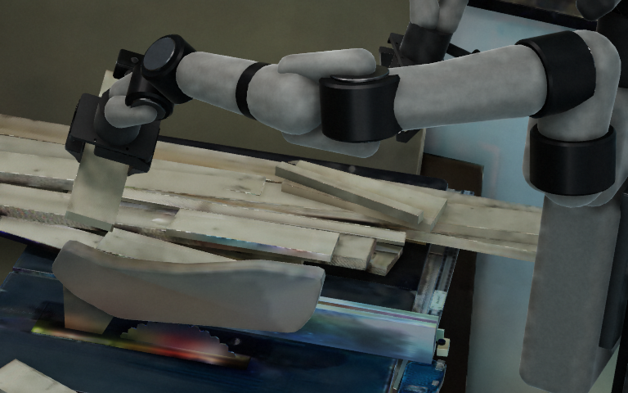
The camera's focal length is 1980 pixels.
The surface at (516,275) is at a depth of 3.41 m.
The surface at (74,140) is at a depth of 2.43 m.
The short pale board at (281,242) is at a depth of 2.84 m.
